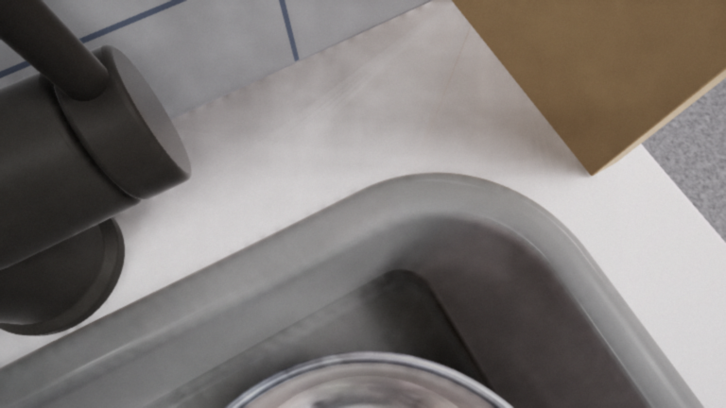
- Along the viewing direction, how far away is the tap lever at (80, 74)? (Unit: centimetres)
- I'd estimate 6.6 cm.
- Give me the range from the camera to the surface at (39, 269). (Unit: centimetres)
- 9.0 cm, roughly.
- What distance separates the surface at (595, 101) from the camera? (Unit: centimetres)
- I'd say 10.6 cm.
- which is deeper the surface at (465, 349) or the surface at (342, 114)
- The surface at (465, 349) sits farther back.
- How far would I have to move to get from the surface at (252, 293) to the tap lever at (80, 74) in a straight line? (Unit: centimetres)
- ~6.2 cm
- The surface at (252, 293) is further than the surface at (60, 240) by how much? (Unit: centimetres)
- 2.6 cm farther.
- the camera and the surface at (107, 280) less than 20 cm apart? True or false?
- True.
